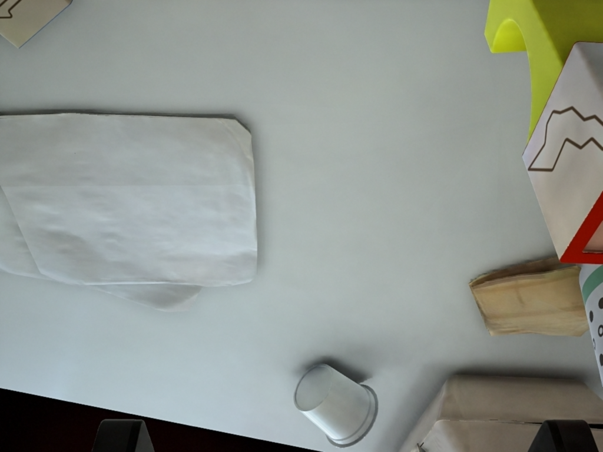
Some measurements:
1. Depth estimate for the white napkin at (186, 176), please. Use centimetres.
approximately 30.8 cm
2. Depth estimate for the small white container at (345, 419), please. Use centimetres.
approximately 44.1 cm
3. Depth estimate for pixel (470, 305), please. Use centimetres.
approximately 40.5 cm
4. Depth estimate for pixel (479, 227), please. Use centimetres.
approximately 34.7 cm
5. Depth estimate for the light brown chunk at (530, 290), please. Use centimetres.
approximately 37.4 cm
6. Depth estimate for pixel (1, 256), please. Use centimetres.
approximately 35.9 cm
